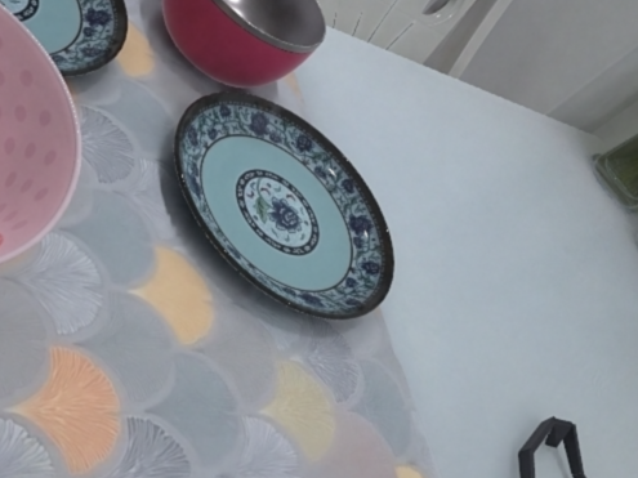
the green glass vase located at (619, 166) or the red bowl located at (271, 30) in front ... the red bowl
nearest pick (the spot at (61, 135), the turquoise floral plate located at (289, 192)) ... the spot at (61, 135)
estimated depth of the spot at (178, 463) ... 312 mm
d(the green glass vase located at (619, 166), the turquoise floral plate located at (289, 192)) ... 620 mm
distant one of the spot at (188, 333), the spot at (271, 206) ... the spot at (271, 206)
